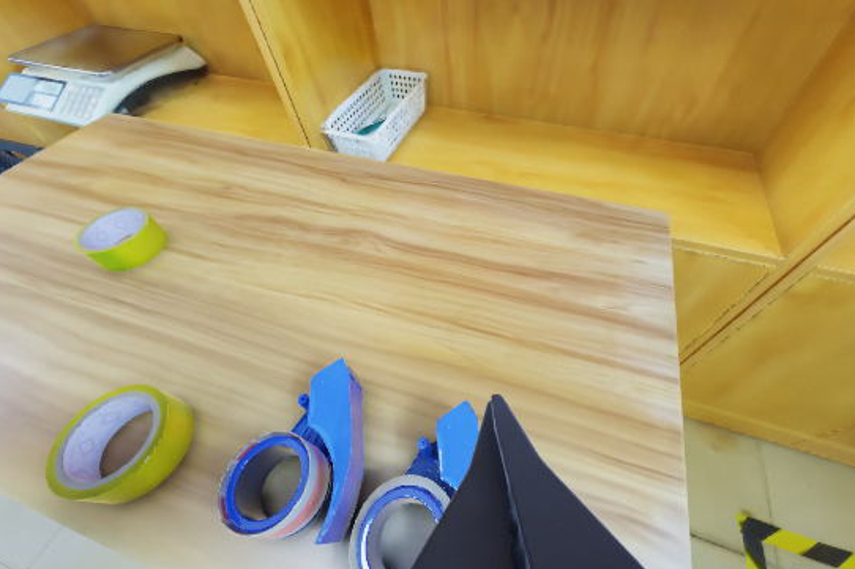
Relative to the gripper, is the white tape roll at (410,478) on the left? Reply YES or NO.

YES

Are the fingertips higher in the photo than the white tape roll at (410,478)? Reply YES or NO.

YES.

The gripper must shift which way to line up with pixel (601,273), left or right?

That's right.

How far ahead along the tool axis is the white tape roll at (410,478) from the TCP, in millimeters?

Approx. 129 millimeters.

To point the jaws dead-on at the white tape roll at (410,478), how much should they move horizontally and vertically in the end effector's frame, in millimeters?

It's 57 millimeters to the left and 214 millimeters down in the gripper's frame.

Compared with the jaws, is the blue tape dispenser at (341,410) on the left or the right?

The answer is left.

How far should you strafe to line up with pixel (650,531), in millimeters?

Approximately 159 millimeters to the right.

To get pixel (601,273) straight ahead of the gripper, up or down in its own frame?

To aim directly at pixel (601,273), the end effector must shift, in its own frame, down.

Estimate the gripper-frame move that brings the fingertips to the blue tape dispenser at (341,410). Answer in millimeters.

In the end effector's own frame, reaching the blue tape dispenser at (341,410) takes a move of 125 millimeters to the left, 172 millimeters down and 165 millimeters forward.

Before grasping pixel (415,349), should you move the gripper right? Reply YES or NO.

NO

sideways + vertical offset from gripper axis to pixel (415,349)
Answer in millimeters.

The in-plane displacement from the gripper axis to pixel (415,349) amounts to 71 millimeters to the left and 184 millimeters down.

